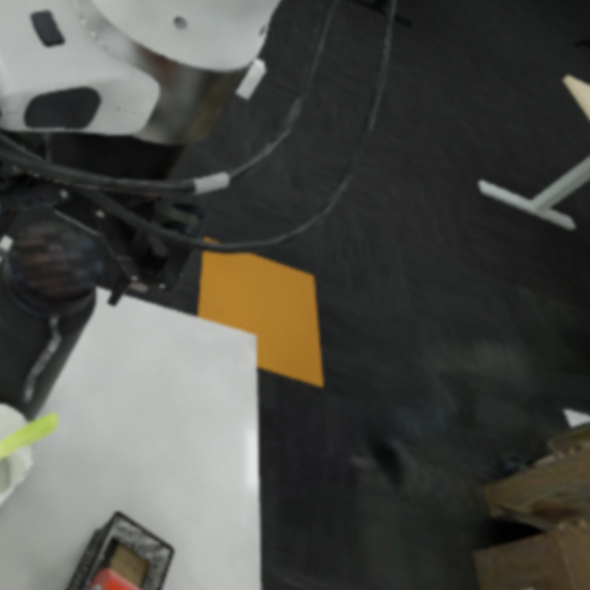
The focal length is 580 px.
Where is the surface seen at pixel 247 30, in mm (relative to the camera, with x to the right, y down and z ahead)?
(-19, -109, 227)

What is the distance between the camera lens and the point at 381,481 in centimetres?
212.7

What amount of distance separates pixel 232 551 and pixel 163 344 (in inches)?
8.61

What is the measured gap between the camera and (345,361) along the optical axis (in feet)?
7.64

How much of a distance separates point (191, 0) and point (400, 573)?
203.5 centimetres

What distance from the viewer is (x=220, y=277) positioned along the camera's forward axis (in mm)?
2202

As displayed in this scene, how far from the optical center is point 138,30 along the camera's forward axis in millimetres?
209

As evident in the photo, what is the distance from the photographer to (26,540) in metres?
0.49

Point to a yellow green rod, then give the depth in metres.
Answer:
[40, 430], 0.438 metres

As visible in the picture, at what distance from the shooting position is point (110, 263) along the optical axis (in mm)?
1954

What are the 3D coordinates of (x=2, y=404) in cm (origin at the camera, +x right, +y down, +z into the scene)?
(-24.0, 9.1, 45.4)

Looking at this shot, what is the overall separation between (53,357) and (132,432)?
7.52 inches

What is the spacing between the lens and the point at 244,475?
0.64 meters

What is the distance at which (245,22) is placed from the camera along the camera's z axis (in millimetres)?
222

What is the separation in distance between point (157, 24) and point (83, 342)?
46.9cm
